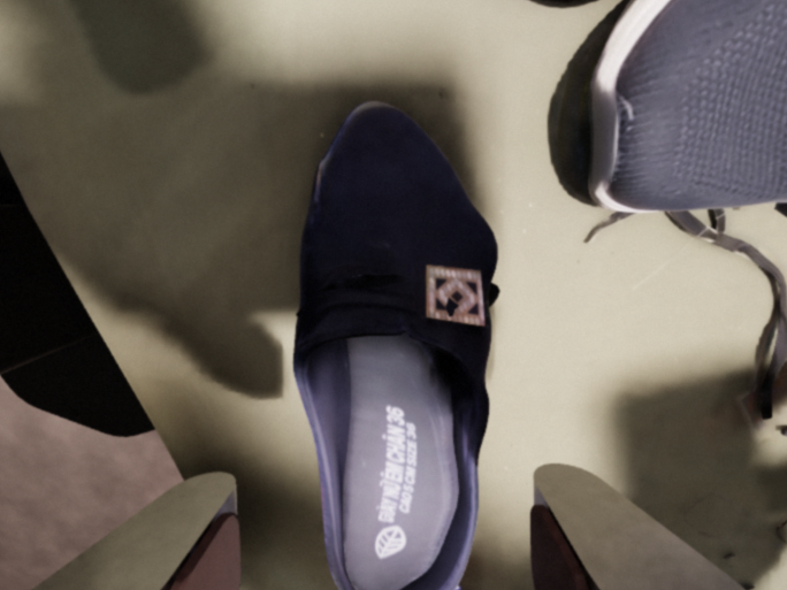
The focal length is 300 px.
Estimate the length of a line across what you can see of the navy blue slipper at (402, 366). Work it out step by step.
Actual size ≈ 7.9 cm
Endpoints: (293, 360), (485, 372)
Apparent size = √((485 − 293)² + (372 − 360)²) = 192 px
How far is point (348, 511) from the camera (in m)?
0.140
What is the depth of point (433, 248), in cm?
11.9
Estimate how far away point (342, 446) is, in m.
0.139
